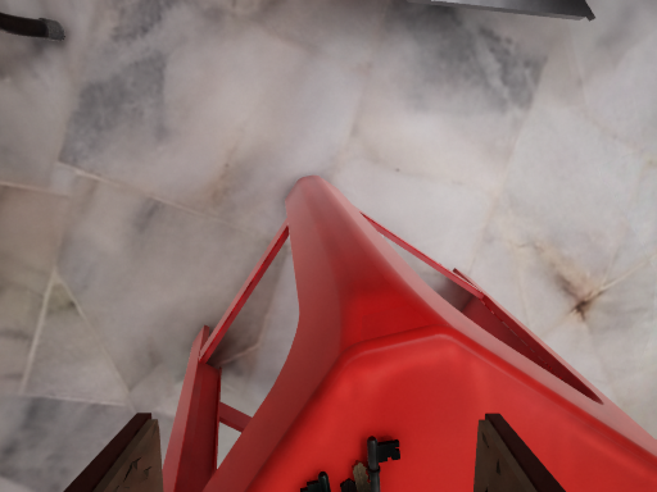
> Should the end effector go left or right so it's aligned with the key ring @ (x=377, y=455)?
right
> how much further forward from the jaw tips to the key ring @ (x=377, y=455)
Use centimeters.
7.4cm
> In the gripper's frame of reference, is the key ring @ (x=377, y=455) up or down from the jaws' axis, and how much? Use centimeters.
5.6cm down
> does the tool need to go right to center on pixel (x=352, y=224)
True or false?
true
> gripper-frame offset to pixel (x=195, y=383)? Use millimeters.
148mm to the left, 157mm down and 320mm forward
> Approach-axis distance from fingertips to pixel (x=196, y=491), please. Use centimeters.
24.9cm
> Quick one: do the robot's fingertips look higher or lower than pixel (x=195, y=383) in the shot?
lower
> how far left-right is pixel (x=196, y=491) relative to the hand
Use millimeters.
126mm to the left
